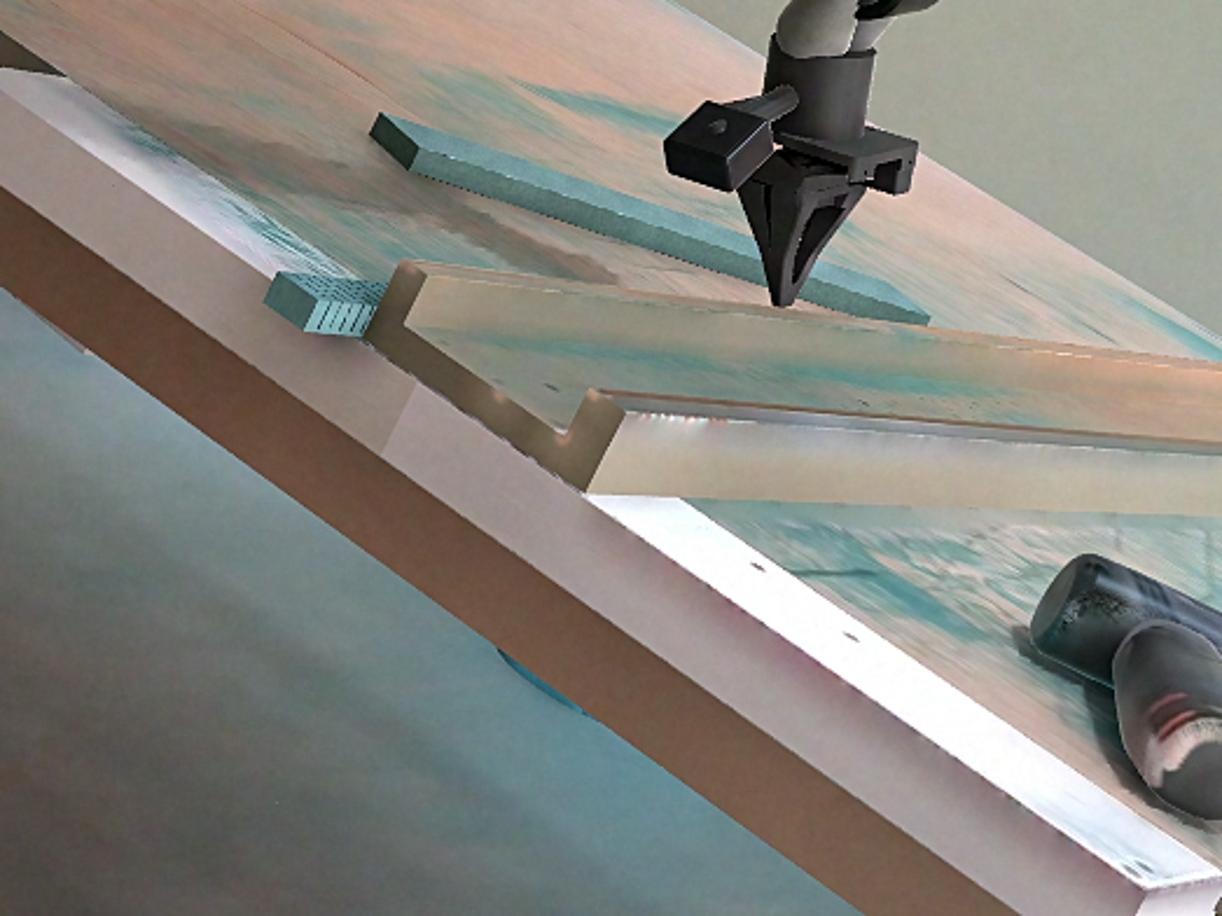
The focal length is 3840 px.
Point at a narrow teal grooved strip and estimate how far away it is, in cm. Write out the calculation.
Location: (302, 297)
Endpoints: (264, 297), (375, 310)
Apparent size = sqrt((375 - 264)**2 + (310 - 297)**2) = 112 px
Physical size ~ 5.3 cm
Distance = focal length * physical size / apparent size = 3840 * 5.3 / 112 = 181.7 cm
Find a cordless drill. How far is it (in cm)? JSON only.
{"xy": [1174, 669], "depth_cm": 171.3}
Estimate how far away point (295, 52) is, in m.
2.261
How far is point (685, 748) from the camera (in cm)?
180.7
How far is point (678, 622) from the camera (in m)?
1.651
